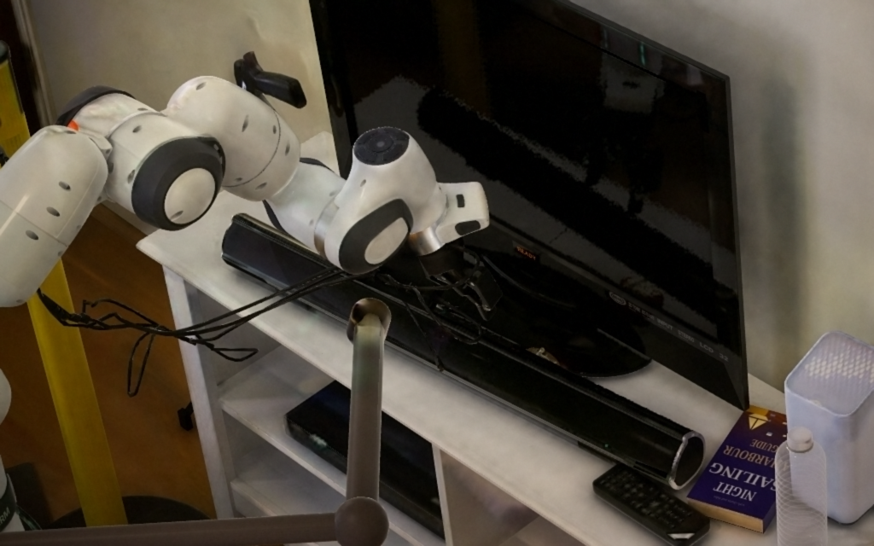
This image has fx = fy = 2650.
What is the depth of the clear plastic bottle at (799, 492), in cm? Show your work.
Real span ≈ 6.0 cm
Edges: (775, 493), (826, 492)
Span in the image = √((826 − 775)² + (493 − 492)²) = 51 px
Distance = focal length × real span / span in the image = 2650 × 6.0 / 51 = 311.8 cm
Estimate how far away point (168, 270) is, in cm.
390.5
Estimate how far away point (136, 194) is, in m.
2.895
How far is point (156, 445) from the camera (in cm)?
446.1
